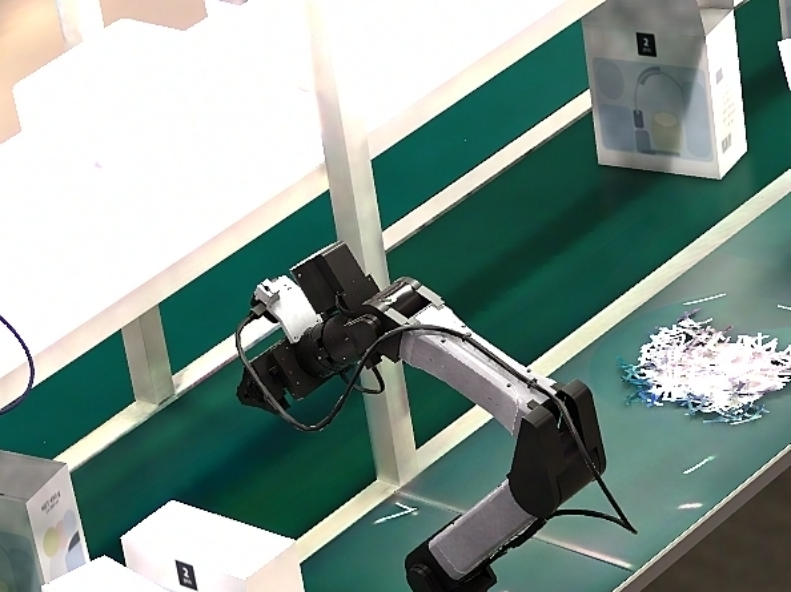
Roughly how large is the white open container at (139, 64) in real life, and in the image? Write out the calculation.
Actual size ~ 25.3 cm
Opposite edges: (26, 151), (206, 39)
Size in pixels = sqrt((206 - 26)**2 + (151 - 39)**2) = 212 px
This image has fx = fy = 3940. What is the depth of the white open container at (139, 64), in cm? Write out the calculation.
Depth = focal length * actual size / size in pixels = 3940 * 25.3 / 212 = 470.2 cm
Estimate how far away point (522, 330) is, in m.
5.115
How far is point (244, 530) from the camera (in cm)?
438.3
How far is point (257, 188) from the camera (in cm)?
456.6
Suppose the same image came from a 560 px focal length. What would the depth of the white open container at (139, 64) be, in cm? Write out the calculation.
Depth = focal length * actual size / size in pixels = 560 * 25.3 / 212 = 66.8 cm
